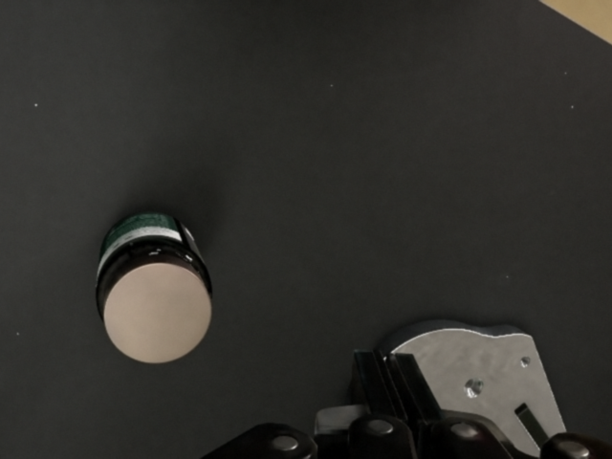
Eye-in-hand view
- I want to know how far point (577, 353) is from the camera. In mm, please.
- The estimated depth of point (577, 353) from the camera is 555 millimetres.
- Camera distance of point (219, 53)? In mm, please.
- From where the picture was taken, point (219, 53) is about 420 millimetres away.
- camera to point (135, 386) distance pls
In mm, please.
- Point (135, 386) sits 454 millimetres from the camera.
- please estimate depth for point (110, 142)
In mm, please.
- Seen from the camera, point (110, 142) lies at a depth of 413 millimetres.
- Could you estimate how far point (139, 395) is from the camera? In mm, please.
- The range from the camera to point (139, 395) is 457 millimetres.
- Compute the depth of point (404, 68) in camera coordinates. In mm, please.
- In this image, the depth of point (404, 68) is roughly 457 millimetres.
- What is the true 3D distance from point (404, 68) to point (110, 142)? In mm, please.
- Taking depth into account, point (404, 68) and point (110, 142) are 208 millimetres apart.
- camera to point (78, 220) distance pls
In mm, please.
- From the lens, point (78, 220) is about 418 millimetres away.
